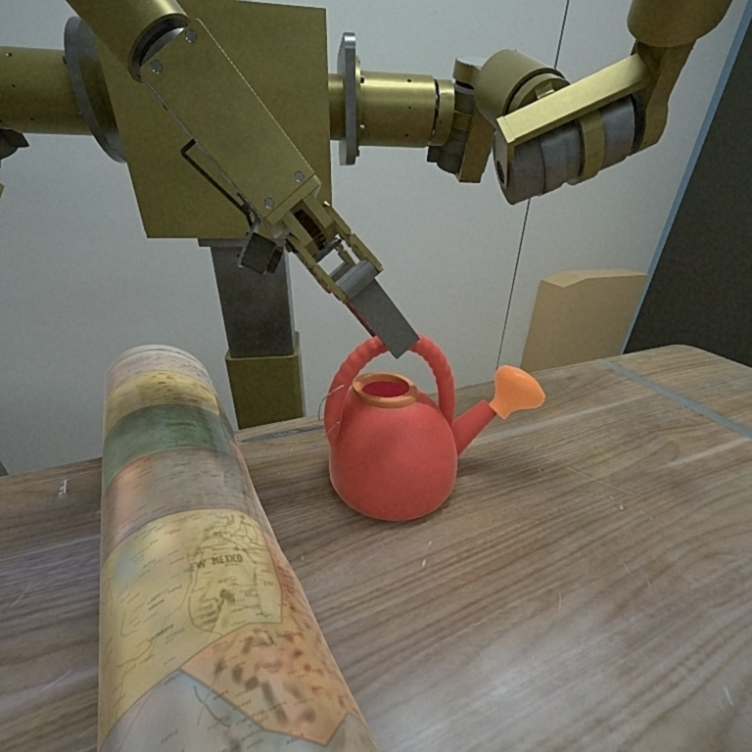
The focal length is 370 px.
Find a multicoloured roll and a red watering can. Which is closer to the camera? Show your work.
Multicoloured roll: at (189, 641), depth: about 14.9 cm
Red watering can: at (384, 454), depth: about 29.8 cm
Depths: 14.9 < 29.8
Closer: multicoloured roll
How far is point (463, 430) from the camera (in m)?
0.353
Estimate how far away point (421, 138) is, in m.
0.623
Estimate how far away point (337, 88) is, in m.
0.567
